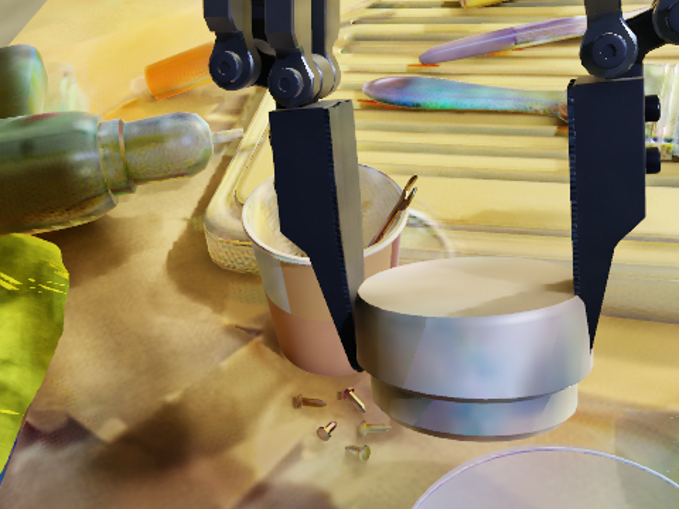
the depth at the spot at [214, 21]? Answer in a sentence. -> It's roughly 19.0cm from the lens.
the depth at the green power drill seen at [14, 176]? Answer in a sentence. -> It's roughly 52.4cm from the lens.
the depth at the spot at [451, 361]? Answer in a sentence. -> It's roughly 18.9cm from the lens.
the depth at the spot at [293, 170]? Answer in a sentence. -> It's roughly 20.1cm from the lens.
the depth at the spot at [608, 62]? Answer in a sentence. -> It's roughly 17.7cm from the lens.
